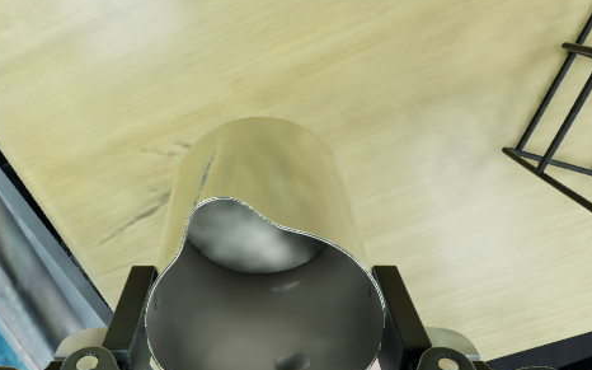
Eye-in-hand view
How much distance separates the camera from the small steel pitcher seen at (275, 336) (mm)? Answer: 178 mm, roughly.
Checking: how far is the spot at pixel (1, 300) from my camera right now (mm)? Answer: The depth is 315 mm.
Given the spot at pixel (375, 332) and the spot at pixel (555, 275), return the one closer to the camera. Answer: Should be the spot at pixel (375, 332).
